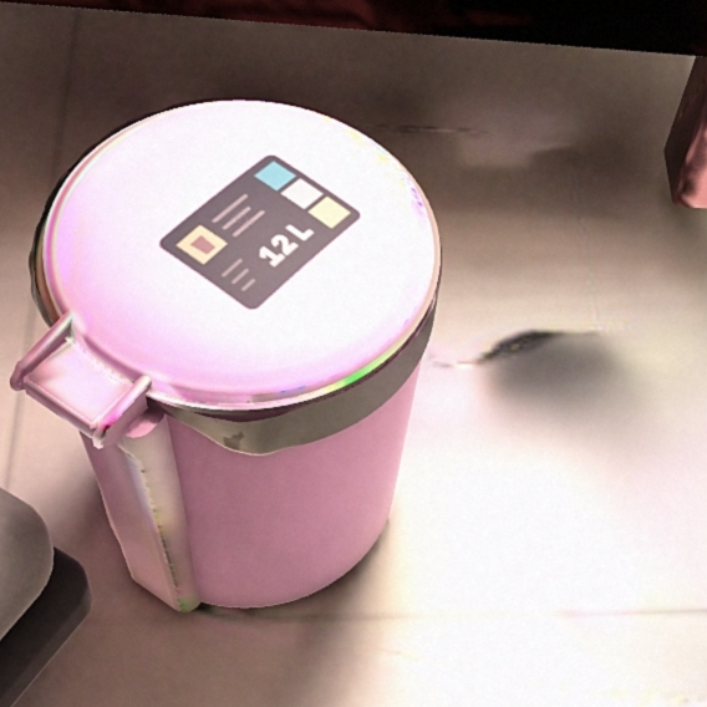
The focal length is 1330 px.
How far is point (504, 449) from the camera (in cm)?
116.8
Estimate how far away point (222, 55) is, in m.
1.380
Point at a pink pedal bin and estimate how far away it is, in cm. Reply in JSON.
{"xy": [193, 383], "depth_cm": 78.4}
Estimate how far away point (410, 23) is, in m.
1.146
